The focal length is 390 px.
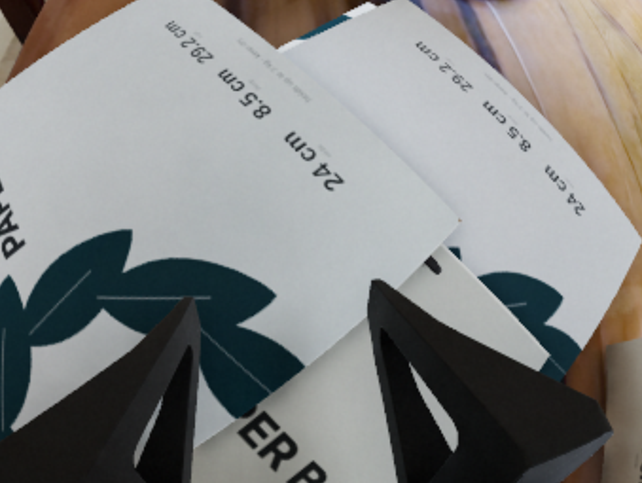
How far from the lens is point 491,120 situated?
0.213m

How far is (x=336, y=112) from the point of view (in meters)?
0.189

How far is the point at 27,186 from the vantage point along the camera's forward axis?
0.518 ft

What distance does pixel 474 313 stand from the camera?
169mm

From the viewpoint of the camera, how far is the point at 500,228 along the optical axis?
7.50 inches

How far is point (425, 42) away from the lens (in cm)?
22.8

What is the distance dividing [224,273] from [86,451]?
0.114 meters

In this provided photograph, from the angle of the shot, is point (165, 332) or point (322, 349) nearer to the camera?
point (165, 332)

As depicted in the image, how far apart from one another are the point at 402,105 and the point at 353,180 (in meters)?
0.066

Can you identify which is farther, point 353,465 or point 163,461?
point 353,465

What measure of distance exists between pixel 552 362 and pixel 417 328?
0.140m

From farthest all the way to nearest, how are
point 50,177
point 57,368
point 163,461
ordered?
point 50,177 > point 57,368 > point 163,461

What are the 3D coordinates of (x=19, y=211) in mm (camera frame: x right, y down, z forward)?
(-150, -12, 153)

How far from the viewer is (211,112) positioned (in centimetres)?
18.2

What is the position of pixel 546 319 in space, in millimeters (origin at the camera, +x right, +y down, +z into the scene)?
(118, 42, 178)

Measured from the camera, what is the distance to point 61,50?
18.8cm

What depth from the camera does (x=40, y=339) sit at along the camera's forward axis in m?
0.137

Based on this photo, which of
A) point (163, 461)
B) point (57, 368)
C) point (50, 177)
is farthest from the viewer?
point (50, 177)

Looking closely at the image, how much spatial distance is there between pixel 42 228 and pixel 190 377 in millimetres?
118

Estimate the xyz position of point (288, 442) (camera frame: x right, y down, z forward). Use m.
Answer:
(-0.010, 0.082, 0.144)

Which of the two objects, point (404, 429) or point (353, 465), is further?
point (353, 465)

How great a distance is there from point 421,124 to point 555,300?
12.1cm

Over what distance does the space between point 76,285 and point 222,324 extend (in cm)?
6.9
